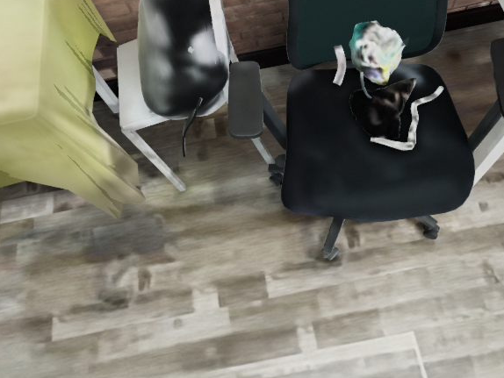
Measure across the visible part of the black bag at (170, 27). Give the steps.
Actual size ≈ 25.6 cm
Endpoints: (137, 27), (226, 27)
Apparent size = 226 - 137 = 89 px
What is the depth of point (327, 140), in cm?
119.7
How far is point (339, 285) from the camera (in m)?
1.467
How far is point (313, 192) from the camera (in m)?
1.146
